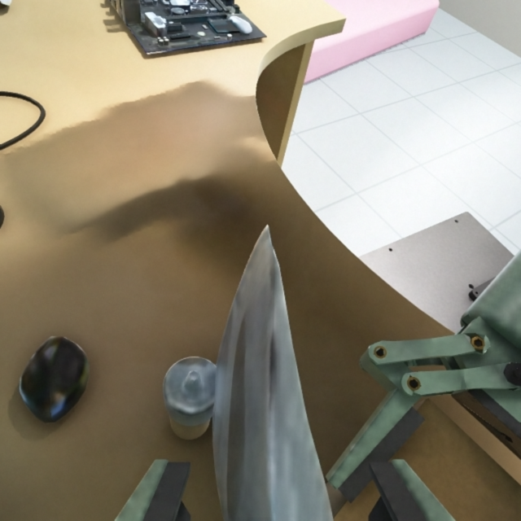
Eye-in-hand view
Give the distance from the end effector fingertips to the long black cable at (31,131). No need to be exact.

Around 15 inches.

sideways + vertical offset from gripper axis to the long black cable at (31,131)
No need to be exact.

Left: 9 inches; up: 8 inches.

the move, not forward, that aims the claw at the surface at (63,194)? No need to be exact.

Left: 7 inches; up: 5 inches.

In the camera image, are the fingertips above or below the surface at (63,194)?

Below.

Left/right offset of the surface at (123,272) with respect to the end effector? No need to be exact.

Left: 5 inches.

